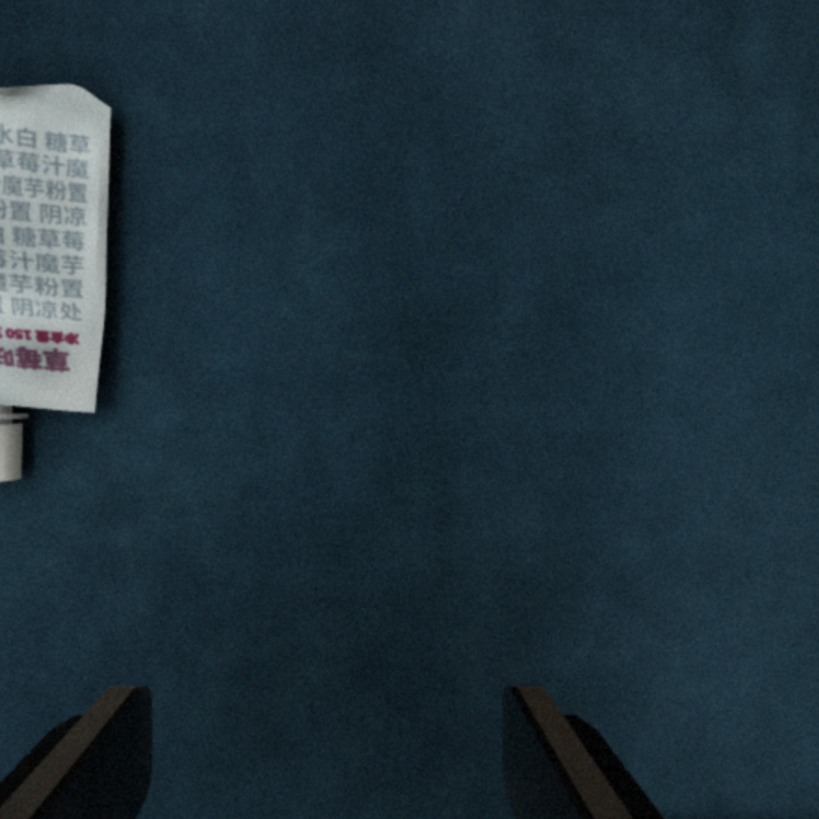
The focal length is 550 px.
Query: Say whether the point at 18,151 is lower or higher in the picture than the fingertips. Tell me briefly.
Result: The point at 18,151 is higher in the picture.
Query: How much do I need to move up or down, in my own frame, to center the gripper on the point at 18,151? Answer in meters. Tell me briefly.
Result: A correction of 0.150m up.
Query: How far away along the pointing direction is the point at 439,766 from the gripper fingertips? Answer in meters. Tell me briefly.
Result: Still 0.100m.
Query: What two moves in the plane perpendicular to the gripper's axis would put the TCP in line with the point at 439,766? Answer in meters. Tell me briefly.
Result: Go 0.037m right and 0.074m down.
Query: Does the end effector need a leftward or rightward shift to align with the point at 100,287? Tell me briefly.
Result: Left for the point at 100,287.
